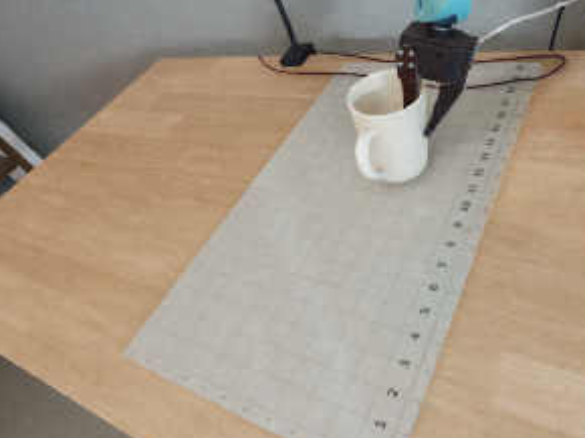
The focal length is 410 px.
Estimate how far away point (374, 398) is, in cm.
32.6
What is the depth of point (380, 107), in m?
0.463
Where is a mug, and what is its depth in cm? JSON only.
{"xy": [380, 126], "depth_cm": 39.9}
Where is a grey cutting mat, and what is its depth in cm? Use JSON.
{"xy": [281, 338], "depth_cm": 38.3}
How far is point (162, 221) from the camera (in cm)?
54.4
